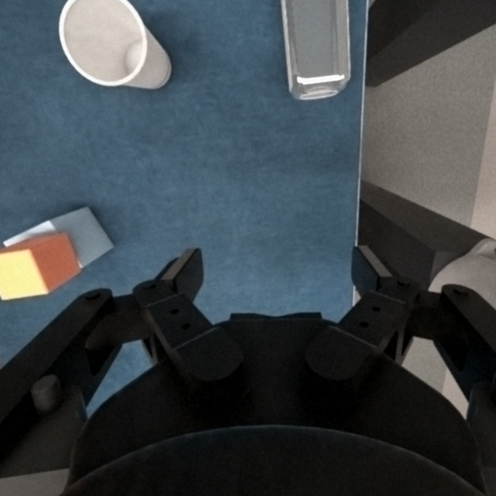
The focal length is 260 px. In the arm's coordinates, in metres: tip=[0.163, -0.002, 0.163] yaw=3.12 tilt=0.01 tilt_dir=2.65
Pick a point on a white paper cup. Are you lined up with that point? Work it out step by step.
White paper cup: pixel (93, 41)
Spot straight below the gripper: (276, 191)
Gap right in the picture ≈ -0.180 m
Gap up in the picture ≈ 0.164 m
Picture right, in the arm's axes = (cos(yaw), sin(yaw)) = (cos(3.12), sin(3.12)) = (-1.000, 0.022)
Picture up, in the arm's axes = (-sin(yaw), cos(yaw)) = (-0.022, -1.000)
Move = gap right · picture right + gap up · picture up = -0.180 · (-1.000, 0.022) + 0.164 · (-0.022, -1.000) = (0.176, -0.168) m
New position = tip + move = (0.163, -0.002) + (0.176, -0.168) = (0.339, -0.170) m
Length of the move = √(0.176² + (-0.168)²) = 0.243 m
Lined up (within 0.02 m)? 0.243 ≥ 0.02, so no
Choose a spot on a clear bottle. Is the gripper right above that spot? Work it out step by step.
Clear bottle: pixel (316, 34)
Spot straight below the gripper: (276, 191)
Gap right in the picture ≈ 0.041 m
Gap up in the picture ≈ 0.166 m
Picture right, in the arm's axes = (cos(yaw), sin(yaw)) = (cos(3.12), sin(3.12)) = (-1.000, 0.022)
Picture up, in the arm's axes = (-sin(yaw), cos(yaw)) = (-0.022, -1.000)
Move = gap right · picture right + gap up · picture up = 0.041 · (-1.000, 0.022) + 0.166 · (-0.022, -1.000) = (-0.045, -0.165) m
New position = tip + move = (0.163, -0.002) + (-0.045, -0.165) = (0.118, -0.167) m
Length of the move = √((-0.045)² + (-0.165)²) = 0.171 m
Lined up (within 0.02 m)? 0.171 ≥ 0.02, so no
